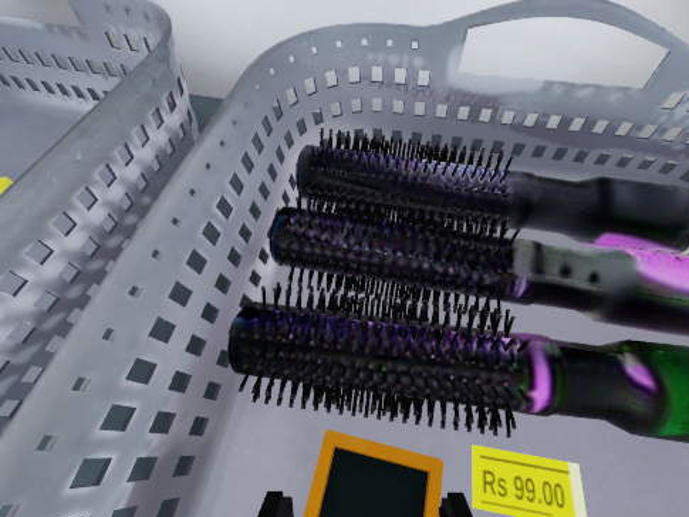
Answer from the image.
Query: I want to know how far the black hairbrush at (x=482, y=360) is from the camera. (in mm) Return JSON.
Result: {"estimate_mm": 97}
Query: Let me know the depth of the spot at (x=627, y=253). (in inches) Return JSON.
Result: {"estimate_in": 4.5}
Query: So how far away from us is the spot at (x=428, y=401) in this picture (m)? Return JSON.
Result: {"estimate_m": 0.097}
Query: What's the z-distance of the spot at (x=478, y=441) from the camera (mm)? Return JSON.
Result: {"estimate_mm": 112}
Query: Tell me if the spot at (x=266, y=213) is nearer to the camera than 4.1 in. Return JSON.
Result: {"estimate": false}
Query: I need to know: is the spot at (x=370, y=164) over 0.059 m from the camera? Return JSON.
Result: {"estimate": true}
